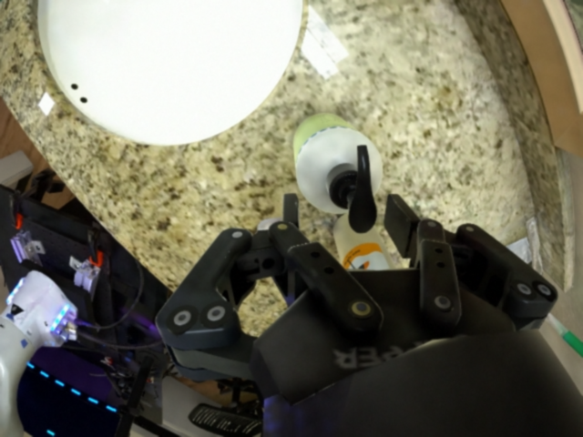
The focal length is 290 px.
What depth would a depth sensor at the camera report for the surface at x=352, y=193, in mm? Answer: 168 mm.
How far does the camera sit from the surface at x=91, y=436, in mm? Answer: 540 mm.
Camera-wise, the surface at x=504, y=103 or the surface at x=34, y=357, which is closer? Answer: The surface at x=504, y=103.
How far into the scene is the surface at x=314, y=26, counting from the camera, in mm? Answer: 253 mm.
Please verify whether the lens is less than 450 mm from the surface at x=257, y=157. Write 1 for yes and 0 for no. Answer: 1
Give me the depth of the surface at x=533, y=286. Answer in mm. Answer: 77 mm.
